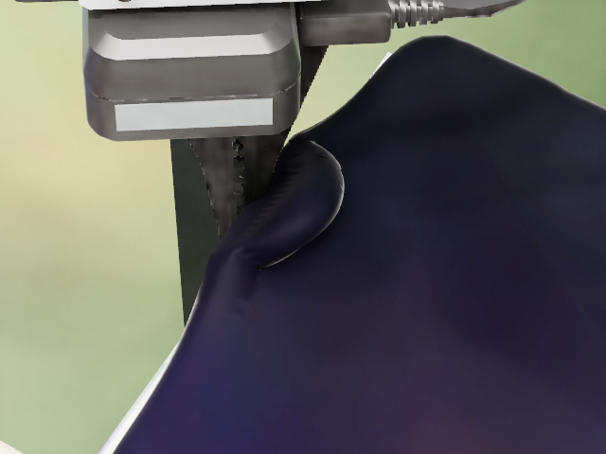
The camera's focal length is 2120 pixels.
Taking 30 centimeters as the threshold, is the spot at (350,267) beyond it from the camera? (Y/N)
Y

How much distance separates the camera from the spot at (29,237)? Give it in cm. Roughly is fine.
It's 129 centimeters away.

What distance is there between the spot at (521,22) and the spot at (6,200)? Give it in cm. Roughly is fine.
It's about 35 centimeters.

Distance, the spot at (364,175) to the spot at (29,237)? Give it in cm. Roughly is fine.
It comes to 80 centimeters.

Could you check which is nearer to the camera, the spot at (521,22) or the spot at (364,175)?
The spot at (364,175) is the nearer one.

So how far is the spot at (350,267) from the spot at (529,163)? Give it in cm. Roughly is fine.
Estimated: 5 centimeters.

